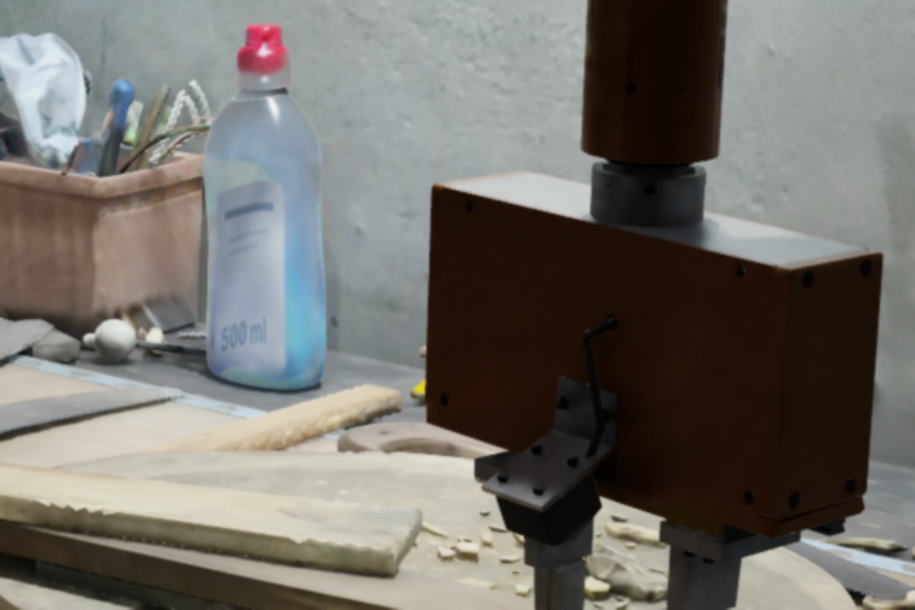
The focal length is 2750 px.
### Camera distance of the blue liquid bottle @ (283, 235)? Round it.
1.7 metres

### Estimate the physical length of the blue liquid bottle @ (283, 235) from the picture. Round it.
0.2 metres

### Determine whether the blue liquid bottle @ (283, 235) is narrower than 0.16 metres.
Yes

